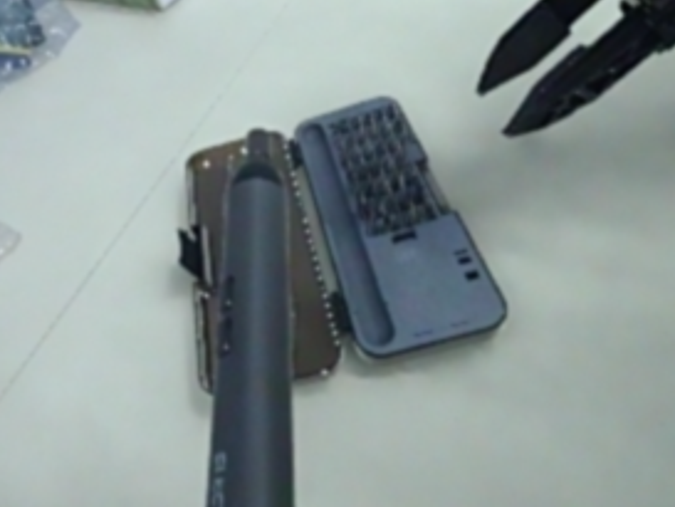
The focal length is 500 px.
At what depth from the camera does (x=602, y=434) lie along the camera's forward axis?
0.242 m

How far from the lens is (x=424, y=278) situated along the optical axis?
283 millimetres

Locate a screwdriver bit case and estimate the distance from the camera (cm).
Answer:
[433,288], 27.9 cm

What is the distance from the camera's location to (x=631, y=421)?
9.60 inches

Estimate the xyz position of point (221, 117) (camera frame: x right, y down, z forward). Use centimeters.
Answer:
(-10.9, -12.2, 43.3)

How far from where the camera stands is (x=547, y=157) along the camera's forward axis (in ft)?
1.136

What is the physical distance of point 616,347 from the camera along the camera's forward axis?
265mm

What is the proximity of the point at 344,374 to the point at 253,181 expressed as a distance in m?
0.175

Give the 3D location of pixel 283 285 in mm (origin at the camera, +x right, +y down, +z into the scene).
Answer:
(-14, 7, 109)

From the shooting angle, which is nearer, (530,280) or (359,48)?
(530,280)

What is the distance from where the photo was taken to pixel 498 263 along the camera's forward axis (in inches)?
11.93

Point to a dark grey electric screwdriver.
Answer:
(255, 404)

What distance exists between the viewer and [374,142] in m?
0.349

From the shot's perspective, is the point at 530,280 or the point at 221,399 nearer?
the point at 221,399

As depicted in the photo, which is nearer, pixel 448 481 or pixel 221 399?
pixel 221 399

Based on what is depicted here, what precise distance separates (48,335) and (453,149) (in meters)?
0.312

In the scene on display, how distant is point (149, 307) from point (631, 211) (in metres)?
0.300

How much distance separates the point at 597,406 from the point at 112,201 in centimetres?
35.7

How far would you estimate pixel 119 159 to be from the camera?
42.2 centimetres
